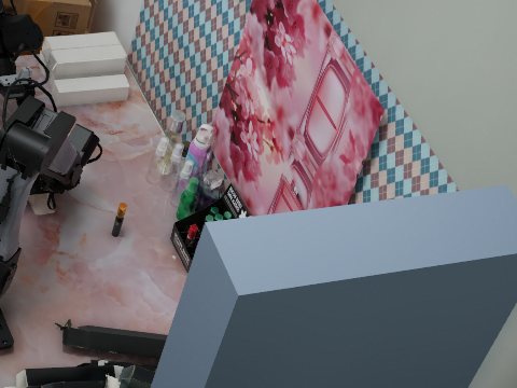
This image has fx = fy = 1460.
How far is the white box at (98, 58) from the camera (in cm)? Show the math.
Actual size: about 17.1 cm
Opposite edges: (48, 63), (127, 56)
Size in pixels = sqrt((127 - 48)^2 + (63 - 56)^2) = 79 px
Distance from the camera = focal length * actual size / size in pixels = 1460 * 17.1 / 79 = 316.0 cm
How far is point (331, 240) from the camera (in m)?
1.84
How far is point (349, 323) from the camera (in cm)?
188.4
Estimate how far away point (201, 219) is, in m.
3.00
